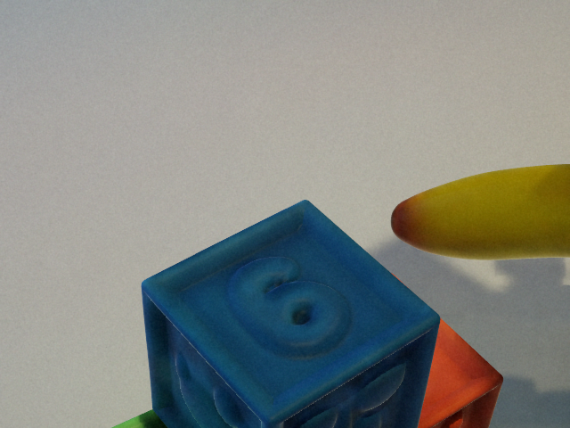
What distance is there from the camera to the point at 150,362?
29.8 centimetres

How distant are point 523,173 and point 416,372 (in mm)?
156

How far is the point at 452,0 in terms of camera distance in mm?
688

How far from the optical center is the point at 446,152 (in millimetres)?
578

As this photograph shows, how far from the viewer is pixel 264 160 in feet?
1.854

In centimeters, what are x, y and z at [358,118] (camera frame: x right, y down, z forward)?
(4.0, -5.2, 59.5)

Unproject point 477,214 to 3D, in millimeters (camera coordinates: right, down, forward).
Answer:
(74, 0, 421)

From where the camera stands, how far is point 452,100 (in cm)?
61.2

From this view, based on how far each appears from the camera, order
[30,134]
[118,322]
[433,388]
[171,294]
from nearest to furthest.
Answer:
1. [171,294]
2. [433,388]
3. [118,322]
4. [30,134]

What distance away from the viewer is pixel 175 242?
51.7 centimetres

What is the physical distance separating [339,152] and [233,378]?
12.85 inches

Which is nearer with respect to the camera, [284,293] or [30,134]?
[284,293]

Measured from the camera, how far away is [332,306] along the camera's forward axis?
27.6 centimetres

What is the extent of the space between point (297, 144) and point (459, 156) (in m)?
0.085

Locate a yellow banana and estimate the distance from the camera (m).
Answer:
(533, 216), 0.412 m

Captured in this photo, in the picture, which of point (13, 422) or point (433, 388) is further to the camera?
point (13, 422)

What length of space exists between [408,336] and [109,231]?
27.6 centimetres

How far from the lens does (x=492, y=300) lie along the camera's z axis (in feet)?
1.646
